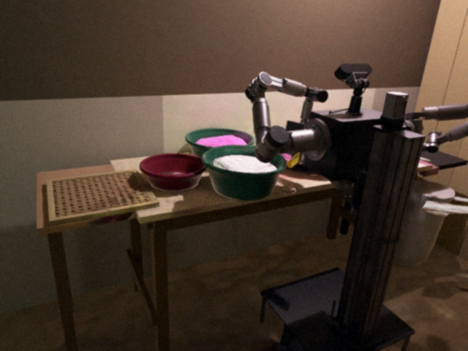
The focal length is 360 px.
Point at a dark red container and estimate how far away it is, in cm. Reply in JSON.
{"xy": [178, 164], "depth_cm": 180.8}
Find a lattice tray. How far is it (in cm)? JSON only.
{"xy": [61, 218], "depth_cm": 130.2}
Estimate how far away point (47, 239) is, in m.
1.951
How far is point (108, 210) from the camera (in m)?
1.368
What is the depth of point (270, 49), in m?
2.147
